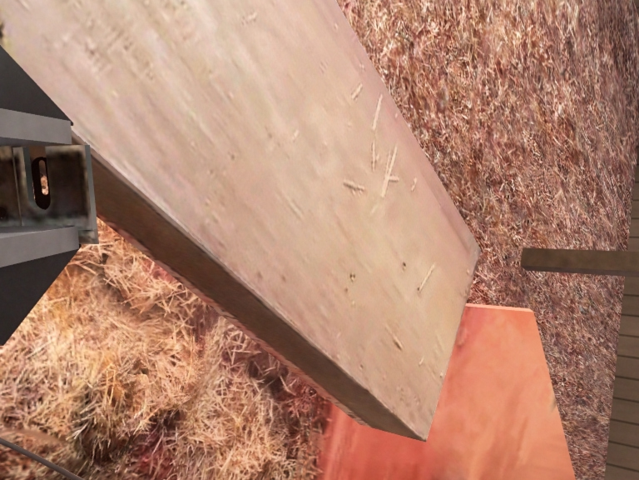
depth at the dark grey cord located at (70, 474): 78.1 centimetres
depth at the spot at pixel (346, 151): 37.1 centimetres
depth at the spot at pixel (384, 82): 195.3 centimetres
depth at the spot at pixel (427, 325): 45.8 centimetres
